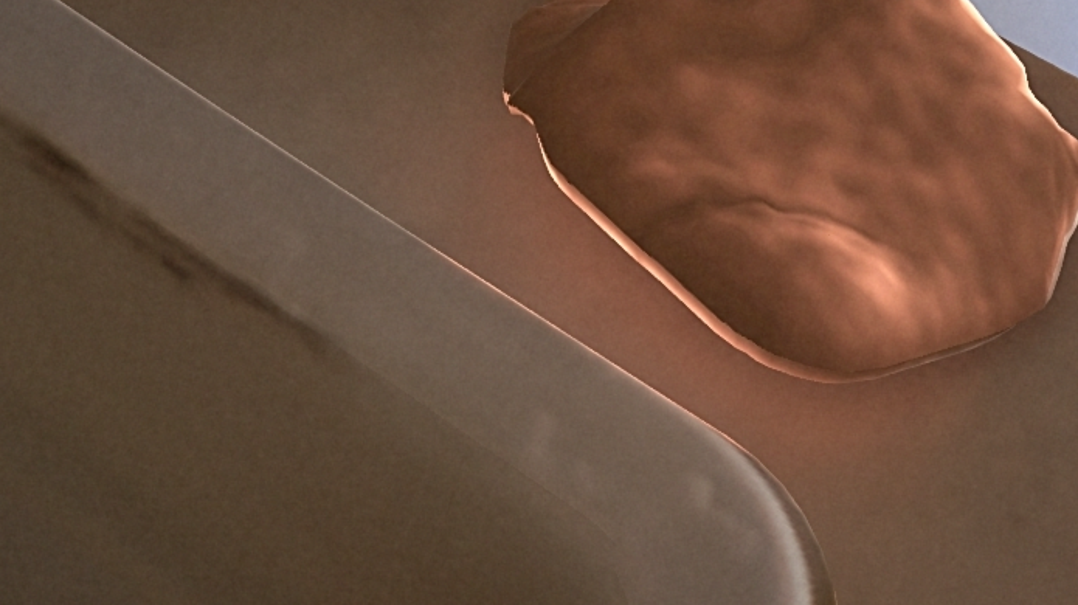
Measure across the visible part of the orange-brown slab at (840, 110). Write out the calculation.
Real size ≈ 9.8 cm
Edges: (651, 273), (969, 0)
Apparent size = √((969 − 651)² + (273 − 0)²) = 419 px
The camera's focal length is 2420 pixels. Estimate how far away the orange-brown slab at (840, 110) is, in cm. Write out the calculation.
Distance from the camera = focal length × real size / apparent size = 2420 × 9.8 / 419 = 56.6 cm
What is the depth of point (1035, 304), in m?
0.56
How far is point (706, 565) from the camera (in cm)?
49.1
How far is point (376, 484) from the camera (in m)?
0.54
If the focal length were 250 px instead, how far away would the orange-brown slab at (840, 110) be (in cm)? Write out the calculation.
Distance from the camera = focal length × real size / apparent size = 250 × 9.8 / 419 = 5.8 cm
